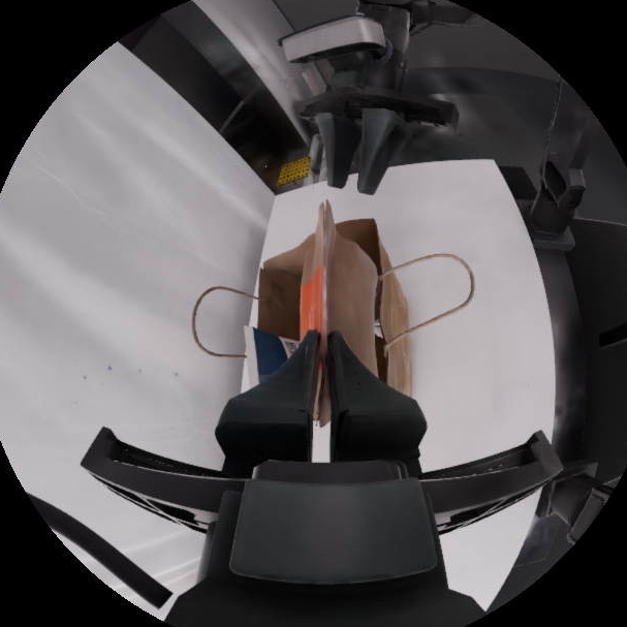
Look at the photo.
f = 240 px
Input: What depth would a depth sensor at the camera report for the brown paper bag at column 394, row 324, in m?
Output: approximately 0.259 metres
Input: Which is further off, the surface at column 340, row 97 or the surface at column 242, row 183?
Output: the surface at column 242, row 183
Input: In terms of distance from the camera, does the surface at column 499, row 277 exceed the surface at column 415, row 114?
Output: yep
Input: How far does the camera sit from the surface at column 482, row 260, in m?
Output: approximately 0.391 metres
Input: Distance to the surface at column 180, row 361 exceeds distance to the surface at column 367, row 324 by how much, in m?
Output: approximately 0.352 metres
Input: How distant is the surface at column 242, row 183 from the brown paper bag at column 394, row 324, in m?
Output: approximately 0.719 metres
